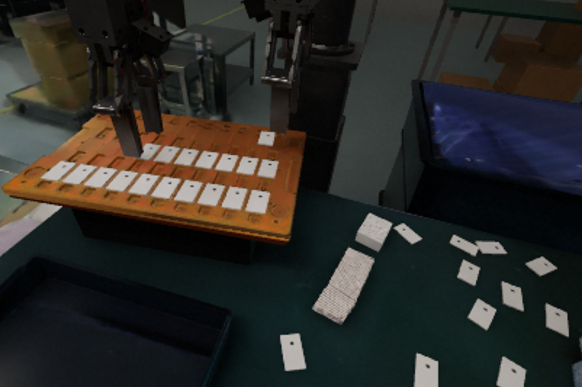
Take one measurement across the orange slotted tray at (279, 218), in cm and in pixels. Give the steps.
Physical span ≈ 31.6 cm
Edges: (58, 148), (298, 186)
Span in the image = √((298 − 58)² + (186 − 148)²) = 243 px
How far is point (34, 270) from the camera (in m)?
0.36
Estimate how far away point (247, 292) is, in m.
0.38
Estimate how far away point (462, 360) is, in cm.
33.3
